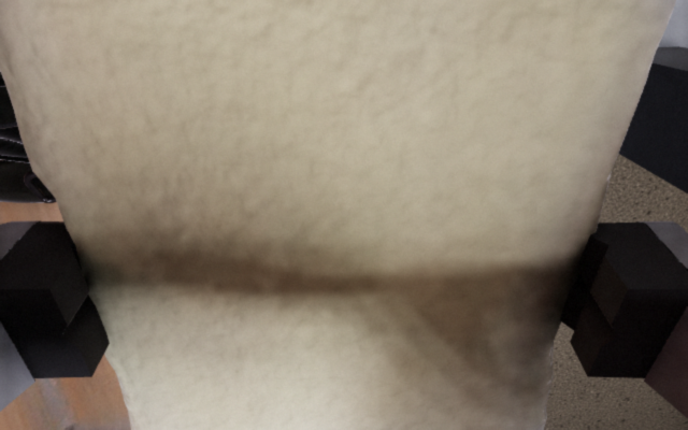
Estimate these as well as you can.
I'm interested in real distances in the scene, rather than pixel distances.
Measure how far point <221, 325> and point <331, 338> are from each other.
1.7 cm.
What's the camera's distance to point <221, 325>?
7.2 cm.
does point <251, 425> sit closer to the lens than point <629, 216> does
Yes.
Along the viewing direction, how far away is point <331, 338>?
7.3 cm.
